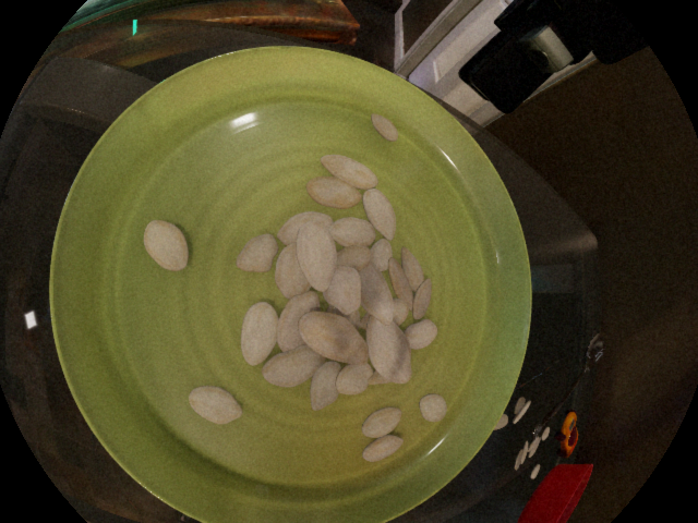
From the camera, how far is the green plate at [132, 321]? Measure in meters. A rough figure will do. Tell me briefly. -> It's about 0.06 meters away.
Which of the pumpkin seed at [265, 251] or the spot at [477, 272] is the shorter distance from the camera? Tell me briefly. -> The pumpkin seed at [265, 251].
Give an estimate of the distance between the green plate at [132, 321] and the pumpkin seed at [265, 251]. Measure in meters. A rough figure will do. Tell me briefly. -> Roughly 0.05 meters in a straight line.
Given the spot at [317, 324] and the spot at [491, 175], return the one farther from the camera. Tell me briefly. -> I'd go with the spot at [491, 175].
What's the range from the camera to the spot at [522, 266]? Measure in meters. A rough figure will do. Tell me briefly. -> About 0.11 meters.
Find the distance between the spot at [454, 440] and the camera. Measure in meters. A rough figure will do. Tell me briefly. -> Estimated at 0.09 meters.
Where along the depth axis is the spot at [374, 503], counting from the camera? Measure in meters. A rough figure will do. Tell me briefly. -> It's about 0.07 meters away.
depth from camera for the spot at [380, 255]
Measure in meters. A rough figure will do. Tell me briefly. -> Looks like 0.09 meters.
